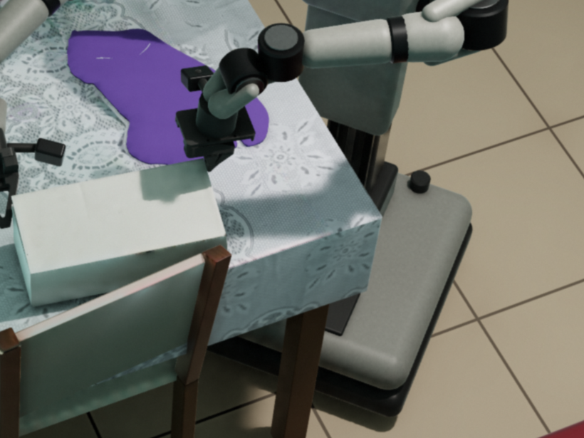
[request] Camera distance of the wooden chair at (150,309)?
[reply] 2.51 m
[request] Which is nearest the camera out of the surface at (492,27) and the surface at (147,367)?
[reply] The surface at (492,27)
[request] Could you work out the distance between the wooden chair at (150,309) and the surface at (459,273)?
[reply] 1.20 m
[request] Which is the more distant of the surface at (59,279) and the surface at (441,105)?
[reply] The surface at (441,105)
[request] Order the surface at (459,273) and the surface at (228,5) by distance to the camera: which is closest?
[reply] The surface at (228,5)
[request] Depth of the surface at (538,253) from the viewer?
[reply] 3.63 m
